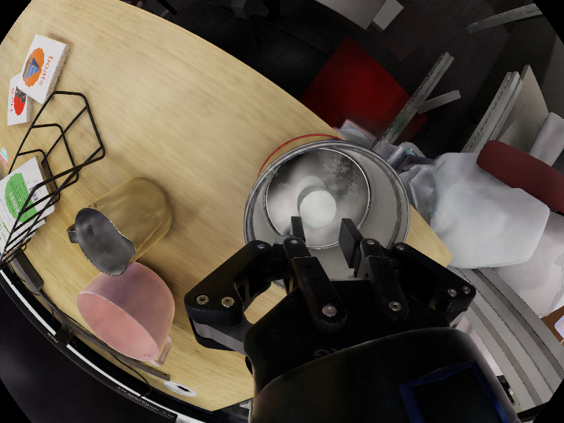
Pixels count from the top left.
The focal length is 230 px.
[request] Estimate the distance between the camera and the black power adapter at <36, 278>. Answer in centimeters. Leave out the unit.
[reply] 28.3
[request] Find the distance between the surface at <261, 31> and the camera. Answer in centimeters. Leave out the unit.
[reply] 73.6
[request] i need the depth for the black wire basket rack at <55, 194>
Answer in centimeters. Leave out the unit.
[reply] 16.8
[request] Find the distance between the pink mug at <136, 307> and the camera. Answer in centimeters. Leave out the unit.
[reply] 19.0
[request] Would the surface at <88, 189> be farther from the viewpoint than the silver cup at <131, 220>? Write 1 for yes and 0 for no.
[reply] 1
